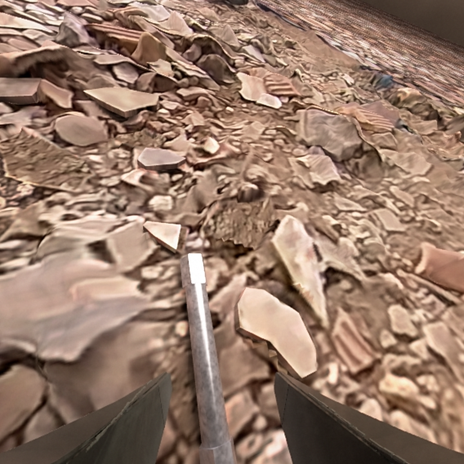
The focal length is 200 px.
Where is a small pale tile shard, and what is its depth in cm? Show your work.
Pixel: (160, 233)
Opposite edges: (148, 233), (177, 238)
Size in the image = sqrt((177 - 148)**2 + (238 - 233)**2) = 29 px
Actual size ~ 2.4 cm
Distance = focal length * actual size / size in the image = 200 * 2.4 / 29 = 16.6 cm
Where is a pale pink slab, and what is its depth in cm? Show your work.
Pixel: (257, 320)
Opposite edges: (239, 298), (316, 361)
Size in the image = sqrt((316 - 239)**2 + (361 - 298)**2) = 99 px
Actual size ~ 6.6 cm
Distance = focal length * actual size / size in the image = 200 * 6.6 / 99 = 13.3 cm
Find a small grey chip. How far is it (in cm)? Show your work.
Pixel: (150, 155)
Opposite edges: (138, 157), (185, 163)
Size in the image = sqrt((185 - 138)**2 + (163 - 157)**2) = 47 px
Actual size ~ 4.7 cm
Distance = focal length * actual size / size in the image = 200 * 4.7 / 47 = 20.0 cm
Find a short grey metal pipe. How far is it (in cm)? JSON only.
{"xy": [217, 430], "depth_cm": 10.2}
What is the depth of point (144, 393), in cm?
6.5
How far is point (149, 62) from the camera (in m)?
0.302
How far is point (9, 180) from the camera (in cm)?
15.7
